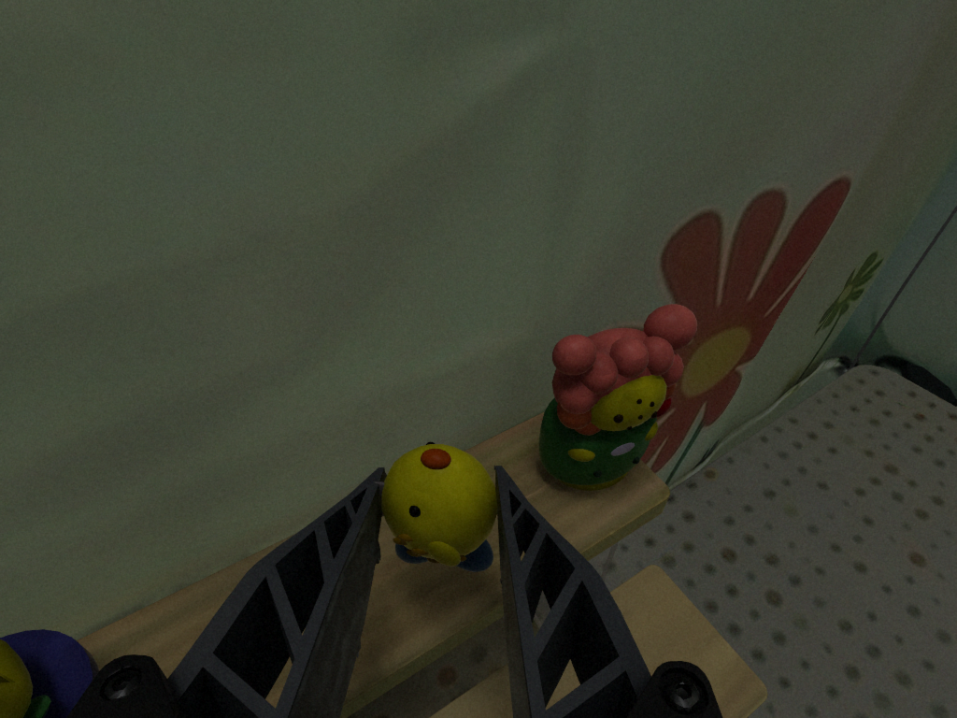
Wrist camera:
which direction should the robot hand go, and how much, to face the colorful figurine at (616, 363) straight on
A) right: 0.047m, then up: 0.021m B) right: 0.047m, then down: 0.021m C) left: 0.047m, then down: 0.021m D) left: 0.047m, then up: 0.021m
=> A)
What's the depth of the colorful figurine at (616, 363) in this frame?
A) 0.149m B) 0.308m
=> A)
